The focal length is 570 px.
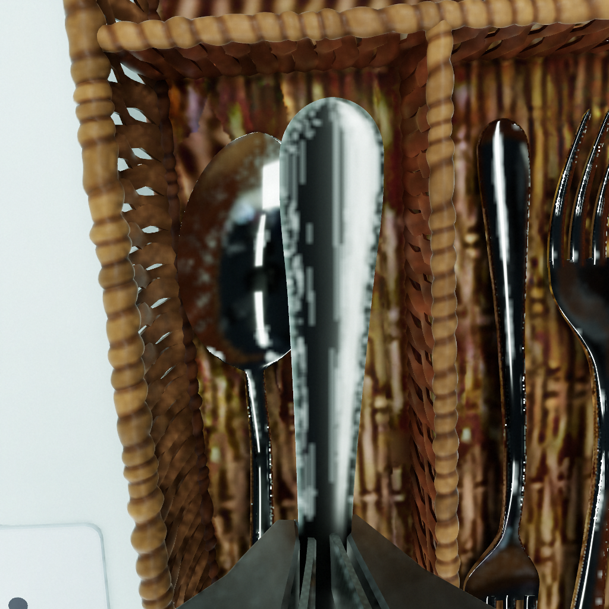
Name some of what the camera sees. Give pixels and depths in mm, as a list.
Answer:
- silver fork (507, 206): 162 mm
- silver spoon (342, 142): 89 mm

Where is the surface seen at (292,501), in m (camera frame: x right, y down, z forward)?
(-0.004, 0.063, 0.184)

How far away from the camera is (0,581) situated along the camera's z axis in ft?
0.62

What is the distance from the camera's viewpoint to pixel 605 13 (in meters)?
0.12

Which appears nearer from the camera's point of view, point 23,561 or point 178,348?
point 178,348

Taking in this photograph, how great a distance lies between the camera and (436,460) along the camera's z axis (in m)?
0.14

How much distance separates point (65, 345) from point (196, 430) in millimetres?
49

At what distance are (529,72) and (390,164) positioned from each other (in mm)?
47

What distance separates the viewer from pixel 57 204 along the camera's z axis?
170 millimetres

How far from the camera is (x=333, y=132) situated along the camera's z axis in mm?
89

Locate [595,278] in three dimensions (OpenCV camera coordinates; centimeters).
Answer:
(8.7, -0.8, 17.0)

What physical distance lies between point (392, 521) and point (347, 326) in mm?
121

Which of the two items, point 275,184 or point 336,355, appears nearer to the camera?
point 336,355

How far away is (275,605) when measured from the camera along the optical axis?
59 millimetres

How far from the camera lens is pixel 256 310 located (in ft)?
0.56

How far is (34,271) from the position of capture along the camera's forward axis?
173mm

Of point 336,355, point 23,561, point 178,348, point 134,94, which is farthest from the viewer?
point 23,561

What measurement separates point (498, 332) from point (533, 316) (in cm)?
1.9
